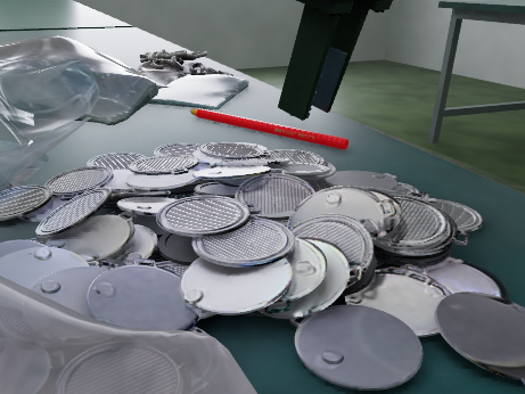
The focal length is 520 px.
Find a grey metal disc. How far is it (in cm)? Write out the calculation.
Location: (351, 335)
Endpoints: (294, 347), (422, 347)
Apparent size = 422 − 294 = 128 px
Physical size ≈ 4.2 cm
Depth = focal length × physical size ÷ apparent size = 520 × 4.2 ÷ 128 = 17.1 cm
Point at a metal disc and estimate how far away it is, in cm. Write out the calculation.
Location: (213, 212)
Endpoints: (156, 216), (250, 216)
Apparent size = 250 − 156 = 94 px
Physical size ≈ 4.1 cm
Depth = focal length × physical size ÷ apparent size = 520 × 4.1 ÷ 94 = 22.7 cm
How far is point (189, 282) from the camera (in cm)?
19.6
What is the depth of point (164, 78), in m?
0.612
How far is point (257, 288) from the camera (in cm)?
18.7
